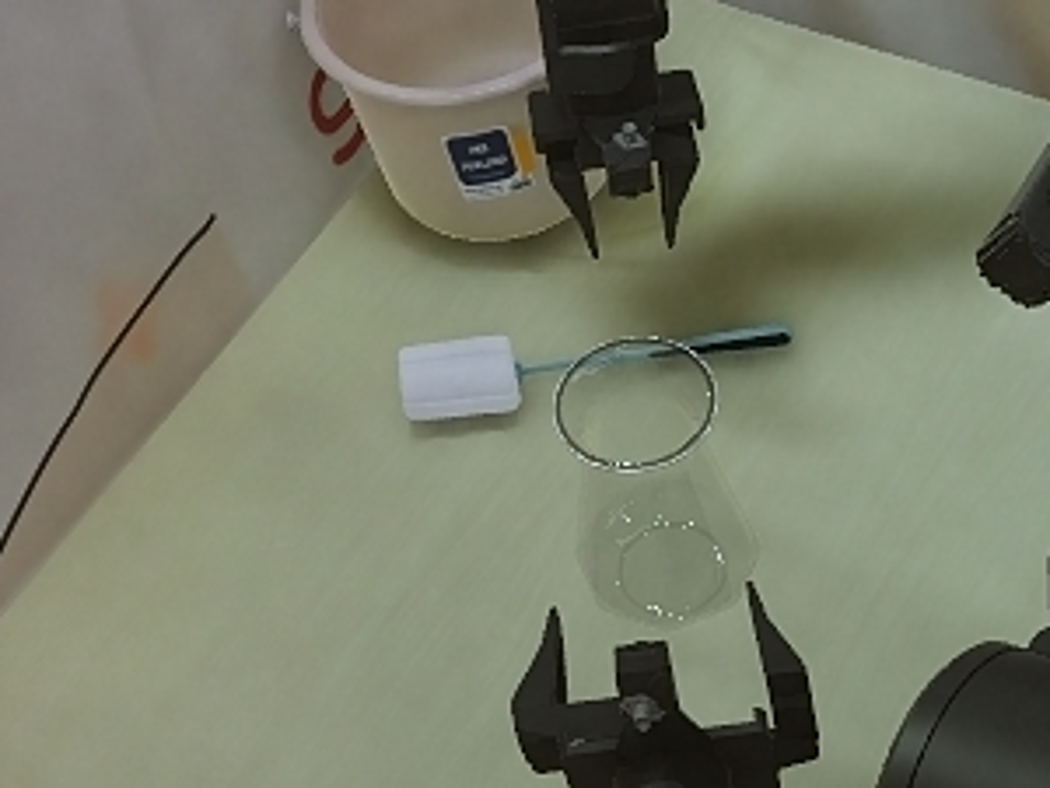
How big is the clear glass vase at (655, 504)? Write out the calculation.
Actual span ≈ 17.8 cm
Opposite edges: (609, 340), (690, 626)
Span in the image = √((690 - 609)² + (626 - 340)²) = 297 px
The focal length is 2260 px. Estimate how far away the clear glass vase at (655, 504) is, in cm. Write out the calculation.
Distance from the camera = focal length · actual span / span in the image = 2260 · 17.8 / 297 = 135.4 cm
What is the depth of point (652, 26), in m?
1.327
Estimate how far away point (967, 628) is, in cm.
129.2
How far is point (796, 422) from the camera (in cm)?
141.5
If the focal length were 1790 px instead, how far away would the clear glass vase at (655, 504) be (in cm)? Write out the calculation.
Distance from the camera = focal length · actual span / span in the image = 1790 · 17.8 / 297 = 107.3 cm
